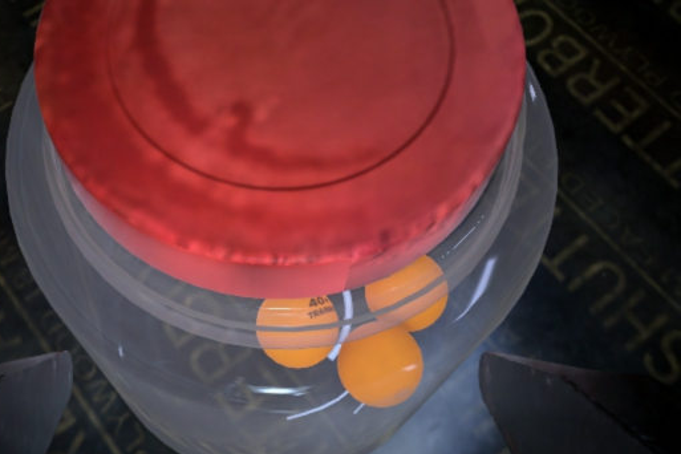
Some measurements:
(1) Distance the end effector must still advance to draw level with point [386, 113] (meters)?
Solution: 0.061
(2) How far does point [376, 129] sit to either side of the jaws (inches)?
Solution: right 1.0
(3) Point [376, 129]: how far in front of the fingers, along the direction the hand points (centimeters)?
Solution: 5.9
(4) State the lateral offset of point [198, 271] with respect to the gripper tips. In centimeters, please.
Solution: left 1.7
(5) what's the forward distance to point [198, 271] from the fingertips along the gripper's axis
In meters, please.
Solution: 0.051
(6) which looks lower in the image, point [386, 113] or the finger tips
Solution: the finger tips
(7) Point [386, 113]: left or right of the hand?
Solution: right
